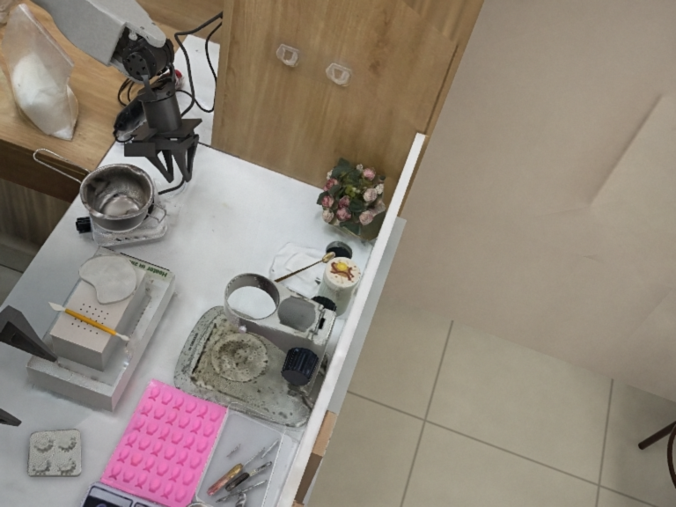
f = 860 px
Depth of the green jar @ (341, 278) from the viewer?

1.52 metres from the camera.

What's the camera depth reading for the pink artificial flowers @ (351, 215)?

Maybe 1.67 metres.

what depth is the spot at (94, 384) at

1.35 metres, roughly.

How far away from the viewer does the grey kidney-shaped slab @ (113, 288) sit?

The depth is 1.37 metres.

